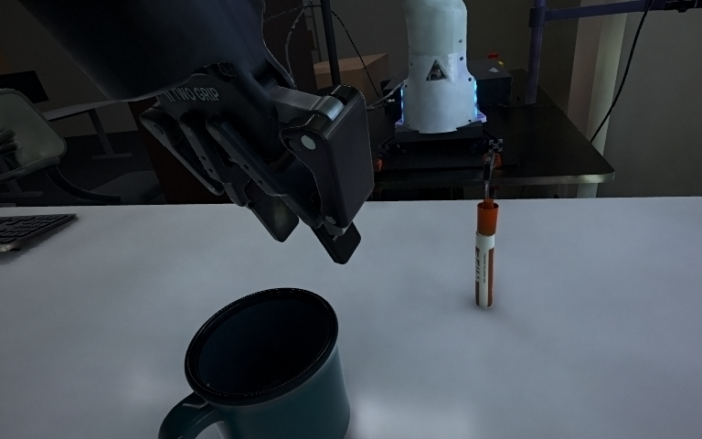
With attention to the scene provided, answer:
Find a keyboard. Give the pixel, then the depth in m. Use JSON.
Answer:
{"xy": [22, 230], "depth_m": 0.710}

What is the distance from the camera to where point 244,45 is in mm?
132

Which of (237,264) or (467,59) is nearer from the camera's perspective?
(237,264)

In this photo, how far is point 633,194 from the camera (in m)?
1.298

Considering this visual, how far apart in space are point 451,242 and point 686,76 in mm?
990

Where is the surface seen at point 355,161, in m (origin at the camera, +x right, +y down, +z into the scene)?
(0.002, -0.023, 0.150)

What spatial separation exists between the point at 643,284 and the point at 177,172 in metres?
1.820

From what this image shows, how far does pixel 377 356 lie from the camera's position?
351 mm

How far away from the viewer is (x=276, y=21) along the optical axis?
5.894 feet

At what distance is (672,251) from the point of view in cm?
42.7

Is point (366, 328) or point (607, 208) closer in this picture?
point (366, 328)

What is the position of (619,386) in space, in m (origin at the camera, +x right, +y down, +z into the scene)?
(0.209, 0.130, 0.291)

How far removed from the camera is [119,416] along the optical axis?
33.0 cm

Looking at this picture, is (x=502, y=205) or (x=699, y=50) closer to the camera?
(x=502, y=205)

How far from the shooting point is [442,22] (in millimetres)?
666

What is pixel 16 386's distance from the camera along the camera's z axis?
381 millimetres

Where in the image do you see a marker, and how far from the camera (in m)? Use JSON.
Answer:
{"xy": [483, 295], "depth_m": 0.378}

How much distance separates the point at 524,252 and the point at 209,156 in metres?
0.406

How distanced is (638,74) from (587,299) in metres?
1.279

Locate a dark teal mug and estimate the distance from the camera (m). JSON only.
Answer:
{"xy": [244, 358], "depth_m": 0.310}
